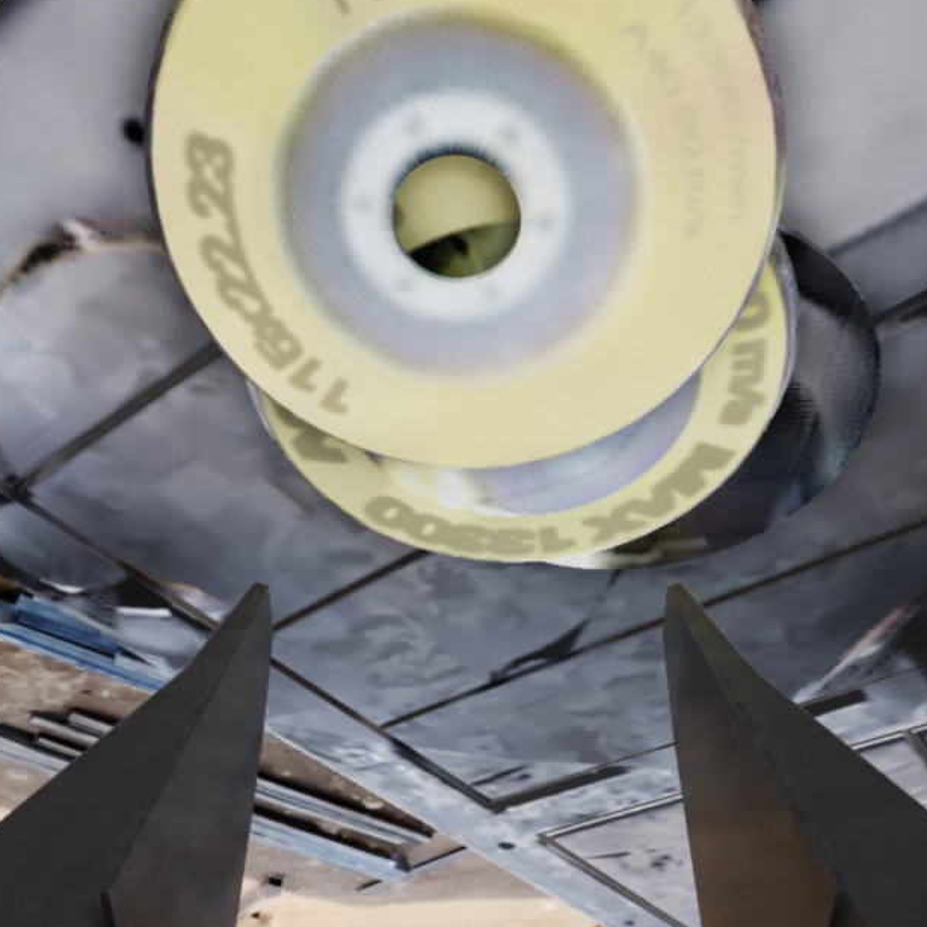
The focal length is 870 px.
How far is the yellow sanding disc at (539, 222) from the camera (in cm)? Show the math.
True span ≈ 10.6 cm
Edge pixels: (153, 222), (777, 222)
Span in the image = 777 − 153 = 624 px
Depth = focal length × true span ÷ span in the image = 870 × 10.6 ÷ 624 = 14.8 cm
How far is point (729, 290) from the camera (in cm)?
15.0
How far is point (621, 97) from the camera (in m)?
0.13
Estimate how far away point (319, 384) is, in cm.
16.6
